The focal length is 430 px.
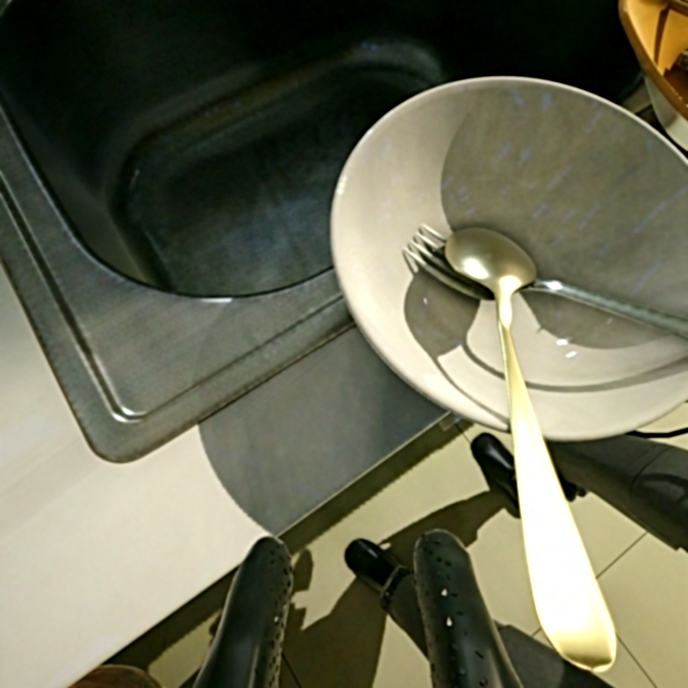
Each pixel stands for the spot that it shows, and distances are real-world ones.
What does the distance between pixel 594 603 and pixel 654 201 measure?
18.3 centimetres

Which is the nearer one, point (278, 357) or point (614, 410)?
point (614, 410)

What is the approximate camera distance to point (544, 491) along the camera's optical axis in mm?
137

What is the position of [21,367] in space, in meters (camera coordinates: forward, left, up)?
(0.223, 0.167, -0.012)

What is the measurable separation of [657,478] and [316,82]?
0.61 metres

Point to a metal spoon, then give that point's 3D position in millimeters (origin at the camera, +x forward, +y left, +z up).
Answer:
(574,615), at (112, -60, -71)

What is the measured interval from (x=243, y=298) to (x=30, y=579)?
16.3cm

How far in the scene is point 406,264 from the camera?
0.23 m

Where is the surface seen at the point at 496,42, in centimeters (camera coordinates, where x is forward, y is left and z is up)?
(47.7, -17.0, 33.5)

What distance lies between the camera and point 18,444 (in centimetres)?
21.0

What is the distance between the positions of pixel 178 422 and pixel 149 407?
2.0 cm

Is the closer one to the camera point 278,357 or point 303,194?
point 278,357

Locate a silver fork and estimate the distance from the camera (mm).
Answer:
(632, 309), 180 mm

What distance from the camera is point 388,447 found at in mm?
214

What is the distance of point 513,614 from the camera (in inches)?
36.03

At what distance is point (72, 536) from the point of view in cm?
19.7

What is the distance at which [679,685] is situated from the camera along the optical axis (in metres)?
0.88

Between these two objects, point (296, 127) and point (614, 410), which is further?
point (296, 127)

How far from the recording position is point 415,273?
0.762 feet
